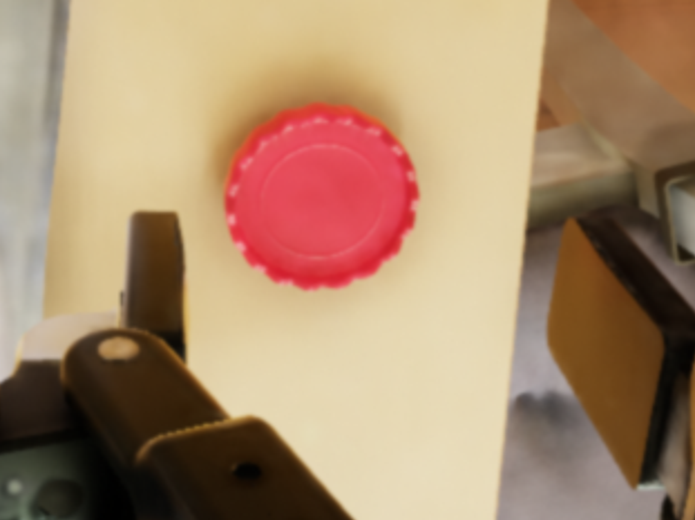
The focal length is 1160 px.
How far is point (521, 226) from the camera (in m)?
0.202
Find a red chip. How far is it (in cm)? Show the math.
Pixel: (343, 164)
Opposite edges: (228, 227), (413, 166)
Apparent span = √((413 − 228)² + (227 − 166)²) = 195 px
True span ≈ 3.2 cm
Distance = focal length × true span / apparent span = 1160 × 3.2 / 195 = 19.0 cm
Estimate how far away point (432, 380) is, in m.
0.215
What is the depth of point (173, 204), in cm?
19.6
